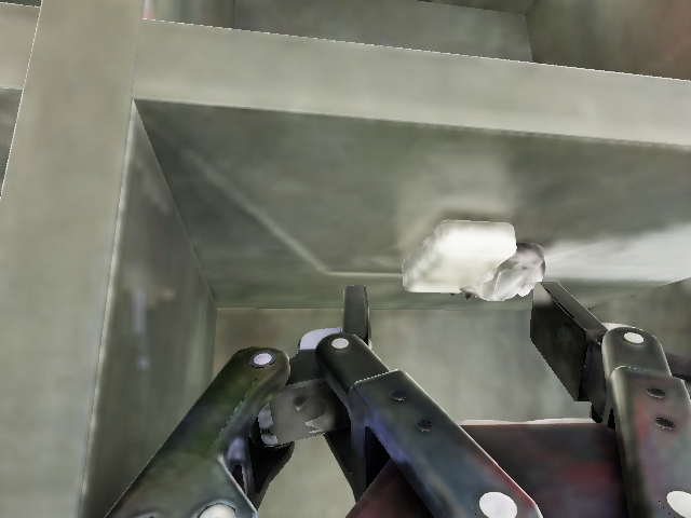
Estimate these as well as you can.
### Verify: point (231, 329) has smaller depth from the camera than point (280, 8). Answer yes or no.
Yes.

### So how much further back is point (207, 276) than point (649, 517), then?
6 in.

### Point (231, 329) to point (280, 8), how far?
9 in.

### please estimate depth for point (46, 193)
3 in.

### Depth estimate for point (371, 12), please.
14 in.

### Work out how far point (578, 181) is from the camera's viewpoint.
5 in.

